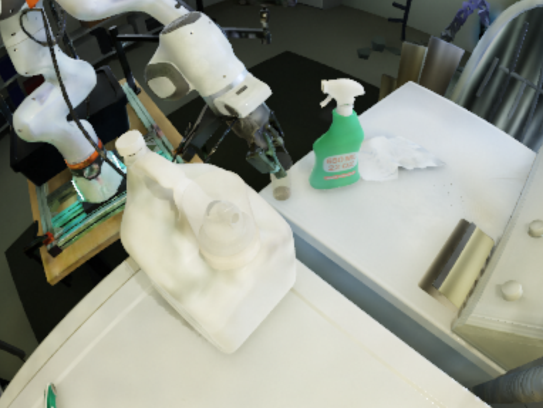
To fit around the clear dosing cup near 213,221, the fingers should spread fifty-five millimetres.
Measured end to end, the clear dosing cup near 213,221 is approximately seventy-nine millimetres.
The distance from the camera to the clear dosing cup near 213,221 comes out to two hundred sixty-five millimetres.
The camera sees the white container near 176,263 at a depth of three hundred twenty-two millimetres.
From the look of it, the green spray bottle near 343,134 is six hundred twenty-three millimetres from the camera.
